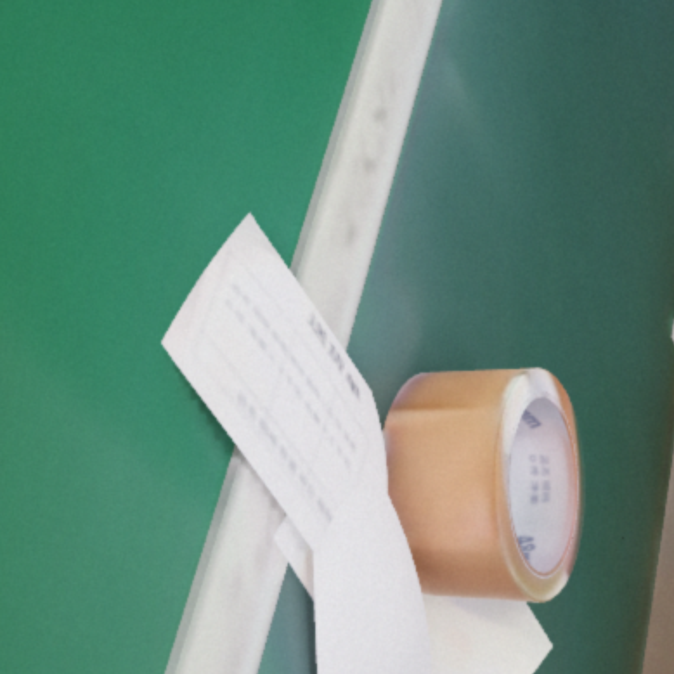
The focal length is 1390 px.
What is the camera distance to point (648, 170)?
96.4cm

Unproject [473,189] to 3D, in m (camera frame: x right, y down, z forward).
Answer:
(0.069, -0.075, 0.714)

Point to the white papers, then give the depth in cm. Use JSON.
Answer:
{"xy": [309, 416], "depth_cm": 54.9}

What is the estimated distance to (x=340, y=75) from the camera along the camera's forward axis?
2.002ft

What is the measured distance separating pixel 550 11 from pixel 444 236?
0.21 metres

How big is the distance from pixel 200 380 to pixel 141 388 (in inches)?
1.19

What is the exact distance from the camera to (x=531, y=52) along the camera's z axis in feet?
2.59

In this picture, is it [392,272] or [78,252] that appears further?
[392,272]

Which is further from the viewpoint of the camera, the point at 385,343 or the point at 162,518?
the point at 385,343

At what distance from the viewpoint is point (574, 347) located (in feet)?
2.71

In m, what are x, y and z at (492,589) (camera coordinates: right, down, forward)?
(0.067, 0.109, 0.607)

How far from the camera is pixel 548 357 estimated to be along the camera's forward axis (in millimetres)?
790

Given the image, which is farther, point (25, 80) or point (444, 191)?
point (444, 191)

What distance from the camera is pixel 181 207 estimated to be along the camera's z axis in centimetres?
50.2

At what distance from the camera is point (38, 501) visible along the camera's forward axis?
0.43 m

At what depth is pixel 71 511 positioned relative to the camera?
1.450 ft

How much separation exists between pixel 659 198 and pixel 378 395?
435mm

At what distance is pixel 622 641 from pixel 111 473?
502 mm
